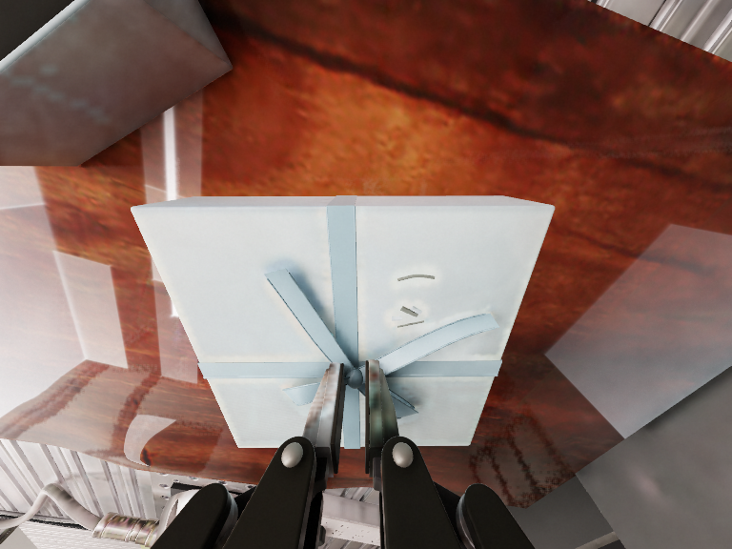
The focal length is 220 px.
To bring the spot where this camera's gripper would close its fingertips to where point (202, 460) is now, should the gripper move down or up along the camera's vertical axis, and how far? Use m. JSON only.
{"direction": "down", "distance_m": 0.232}

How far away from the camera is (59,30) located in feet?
0.263

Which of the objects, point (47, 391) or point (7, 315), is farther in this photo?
point (47, 391)

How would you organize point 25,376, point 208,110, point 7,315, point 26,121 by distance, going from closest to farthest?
point 26,121 < point 208,110 < point 7,315 < point 25,376

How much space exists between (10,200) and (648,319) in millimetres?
589

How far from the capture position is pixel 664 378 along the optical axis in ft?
0.867

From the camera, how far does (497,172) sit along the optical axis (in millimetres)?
166

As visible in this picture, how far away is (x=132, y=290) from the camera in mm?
213

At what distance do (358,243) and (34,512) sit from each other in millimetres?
834

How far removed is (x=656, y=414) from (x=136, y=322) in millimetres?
648

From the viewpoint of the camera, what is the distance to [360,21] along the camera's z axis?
0.429ft

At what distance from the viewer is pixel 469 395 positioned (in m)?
0.119

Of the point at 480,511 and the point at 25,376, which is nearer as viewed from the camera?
the point at 480,511

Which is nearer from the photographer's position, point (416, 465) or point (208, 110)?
point (416, 465)

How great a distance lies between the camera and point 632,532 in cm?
29.1

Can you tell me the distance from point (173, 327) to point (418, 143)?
295 mm

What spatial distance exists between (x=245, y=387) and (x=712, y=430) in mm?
501

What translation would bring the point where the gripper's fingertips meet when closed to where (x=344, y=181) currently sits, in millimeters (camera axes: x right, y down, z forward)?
(-11, -121, 63)

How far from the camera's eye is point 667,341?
0.239 meters

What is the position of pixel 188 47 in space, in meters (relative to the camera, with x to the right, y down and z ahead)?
(-0.089, -0.114, 0.110)

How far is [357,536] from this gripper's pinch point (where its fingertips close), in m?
0.533

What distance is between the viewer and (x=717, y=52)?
13.7 centimetres

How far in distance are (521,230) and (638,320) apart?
0.275 meters

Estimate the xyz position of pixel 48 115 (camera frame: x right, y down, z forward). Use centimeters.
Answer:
(-16.2, -8.1, 11.2)

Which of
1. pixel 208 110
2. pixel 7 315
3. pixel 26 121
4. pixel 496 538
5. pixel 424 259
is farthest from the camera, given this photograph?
pixel 7 315

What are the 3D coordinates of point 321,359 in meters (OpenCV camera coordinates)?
(-0.022, 0.042, 0.107)

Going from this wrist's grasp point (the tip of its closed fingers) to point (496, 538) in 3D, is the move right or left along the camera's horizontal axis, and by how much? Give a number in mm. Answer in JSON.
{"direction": "right", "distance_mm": 35}
